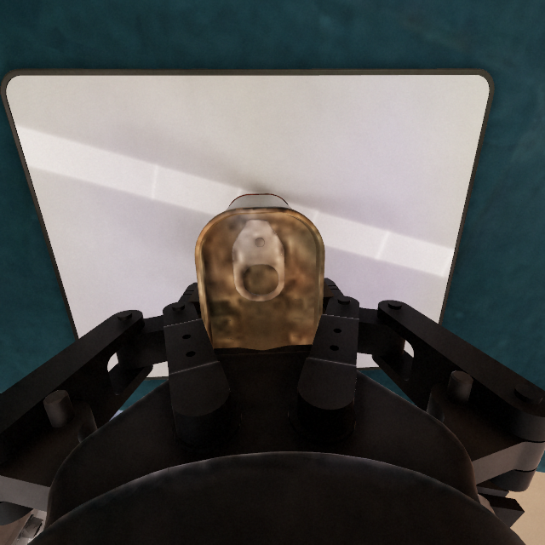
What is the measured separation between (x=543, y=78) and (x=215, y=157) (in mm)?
221

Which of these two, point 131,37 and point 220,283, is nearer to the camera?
point 220,283

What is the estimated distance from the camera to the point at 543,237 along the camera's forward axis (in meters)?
0.229

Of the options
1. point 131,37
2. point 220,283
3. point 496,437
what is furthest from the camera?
point 131,37

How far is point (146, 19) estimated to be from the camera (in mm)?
166

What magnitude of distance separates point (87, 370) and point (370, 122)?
0.660ft

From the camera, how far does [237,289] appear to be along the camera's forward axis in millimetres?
117

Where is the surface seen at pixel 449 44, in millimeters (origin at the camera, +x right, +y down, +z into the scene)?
(110, -141, 179)

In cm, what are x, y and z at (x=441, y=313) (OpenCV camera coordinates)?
(14.2, 3.5, 24.2)

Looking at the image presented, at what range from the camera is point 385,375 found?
270 mm

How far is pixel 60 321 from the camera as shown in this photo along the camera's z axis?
232 millimetres

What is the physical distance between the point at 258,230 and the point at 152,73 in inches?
5.39

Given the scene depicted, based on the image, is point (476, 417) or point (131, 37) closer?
point (476, 417)

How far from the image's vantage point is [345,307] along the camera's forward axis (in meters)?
0.110

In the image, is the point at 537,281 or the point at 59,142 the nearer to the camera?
the point at 59,142

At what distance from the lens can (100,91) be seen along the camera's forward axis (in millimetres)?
173

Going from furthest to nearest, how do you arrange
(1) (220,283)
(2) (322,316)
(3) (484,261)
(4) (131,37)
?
(3) (484,261) → (4) (131,37) → (1) (220,283) → (2) (322,316)

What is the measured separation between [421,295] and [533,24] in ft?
0.606

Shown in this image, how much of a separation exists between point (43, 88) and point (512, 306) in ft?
1.244

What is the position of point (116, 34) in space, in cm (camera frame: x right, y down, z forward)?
(-9.1, -13.9, 16.8)

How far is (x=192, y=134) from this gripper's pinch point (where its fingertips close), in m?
0.112

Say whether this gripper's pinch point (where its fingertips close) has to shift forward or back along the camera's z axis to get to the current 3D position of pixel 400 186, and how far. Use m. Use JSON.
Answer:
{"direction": "forward", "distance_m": 0.047}

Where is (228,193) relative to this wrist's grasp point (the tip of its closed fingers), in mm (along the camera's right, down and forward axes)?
(-24, -64, 43)

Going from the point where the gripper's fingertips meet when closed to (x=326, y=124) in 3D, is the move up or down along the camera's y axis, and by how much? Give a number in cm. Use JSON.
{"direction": "up", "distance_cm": 10.5}

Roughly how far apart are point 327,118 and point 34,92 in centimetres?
17.8

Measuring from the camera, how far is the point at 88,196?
19.4 centimetres

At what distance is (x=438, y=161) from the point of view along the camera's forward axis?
0.198m
